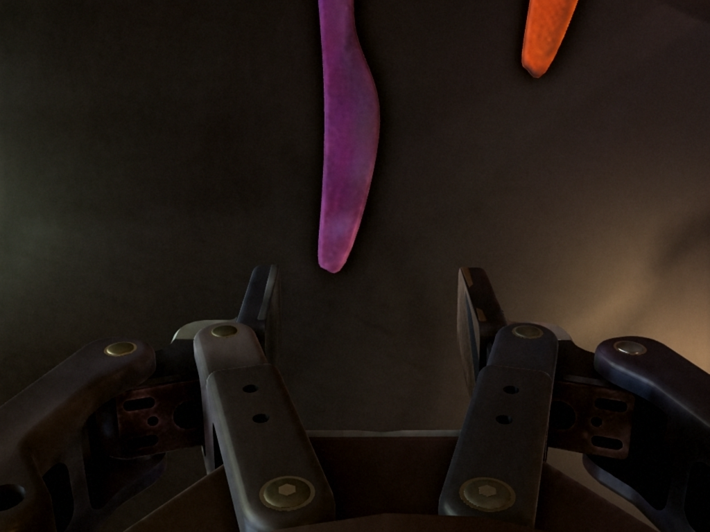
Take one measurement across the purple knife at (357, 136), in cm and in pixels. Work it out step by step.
True size ≈ 2.0 cm
Opposite edges: (324, 136), (379, 136)
Apparent size = 379 − 324 = 55 px
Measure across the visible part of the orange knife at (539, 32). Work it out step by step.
True size ≈ 1.4 cm
Opposite edges: (525, 27), (561, 40)
Apparent size = √((561 − 525)² + (40 − 27)²) = 38 px
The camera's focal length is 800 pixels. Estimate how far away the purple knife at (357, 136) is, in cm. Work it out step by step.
Depth = focal length × true size / apparent size = 800 × 2.0 / 55 = 29.1 cm
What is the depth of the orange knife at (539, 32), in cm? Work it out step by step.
Depth = focal length × true size / apparent size = 800 × 1.4 / 38 = 29.5 cm
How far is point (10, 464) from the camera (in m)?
0.11
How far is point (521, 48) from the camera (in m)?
0.29
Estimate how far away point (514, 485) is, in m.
0.10
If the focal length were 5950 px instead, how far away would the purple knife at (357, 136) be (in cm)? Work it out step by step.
Depth = focal length × true size / apparent size = 5950 × 2.0 / 55 = 216.4 cm
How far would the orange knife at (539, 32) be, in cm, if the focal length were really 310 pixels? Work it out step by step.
Depth = focal length × true size / apparent size = 310 × 1.4 / 38 = 11.4 cm
